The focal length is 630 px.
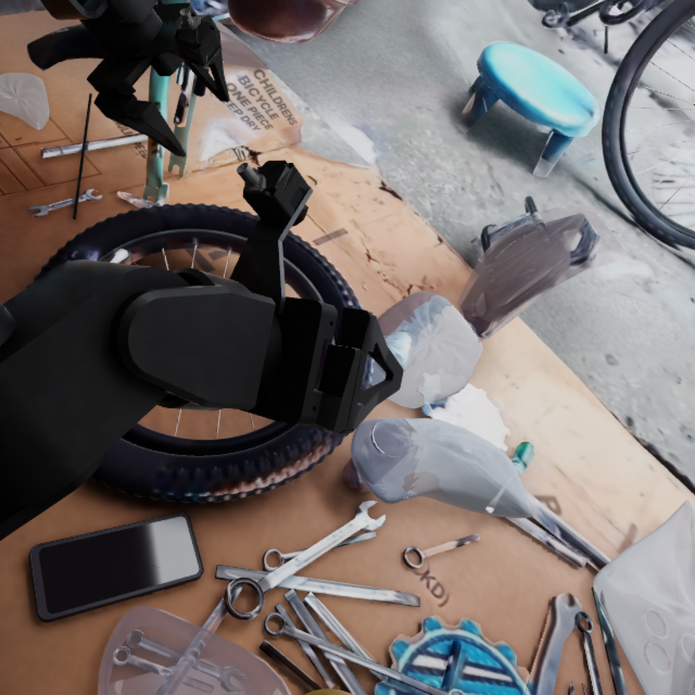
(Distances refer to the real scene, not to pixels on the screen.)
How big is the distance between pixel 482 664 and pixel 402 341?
1.435 ft

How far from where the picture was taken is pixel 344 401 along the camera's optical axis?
13.06 inches

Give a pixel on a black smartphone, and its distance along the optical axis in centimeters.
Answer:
(99,579), 62.7 centimeters

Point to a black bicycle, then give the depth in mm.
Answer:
(621, 181), 1542 mm

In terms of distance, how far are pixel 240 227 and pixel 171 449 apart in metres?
0.343

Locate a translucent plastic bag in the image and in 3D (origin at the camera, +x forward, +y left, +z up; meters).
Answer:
(403,452), at (0.749, -0.066, -0.124)

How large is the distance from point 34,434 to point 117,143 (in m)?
0.917

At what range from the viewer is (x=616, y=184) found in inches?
61.03

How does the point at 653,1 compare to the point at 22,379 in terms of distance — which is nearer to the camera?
the point at 22,379

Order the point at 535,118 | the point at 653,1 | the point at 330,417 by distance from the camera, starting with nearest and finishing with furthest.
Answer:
the point at 330,417, the point at 535,118, the point at 653,1

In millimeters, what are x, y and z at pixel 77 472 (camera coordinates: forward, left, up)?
(255, 109, -51)

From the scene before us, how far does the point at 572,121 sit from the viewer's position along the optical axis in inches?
58.72

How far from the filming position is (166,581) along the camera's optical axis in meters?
0.651

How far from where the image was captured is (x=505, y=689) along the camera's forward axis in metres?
0.724

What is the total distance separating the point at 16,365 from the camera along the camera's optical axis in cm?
23.1

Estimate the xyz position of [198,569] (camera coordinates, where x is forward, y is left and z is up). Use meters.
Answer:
(0.671, 0.159, -0.236)

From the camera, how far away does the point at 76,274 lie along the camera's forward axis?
276 millimetres

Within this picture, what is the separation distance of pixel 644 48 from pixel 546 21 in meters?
0.519

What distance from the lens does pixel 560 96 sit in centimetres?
154.3

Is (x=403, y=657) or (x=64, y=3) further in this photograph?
(x=403, y=657)
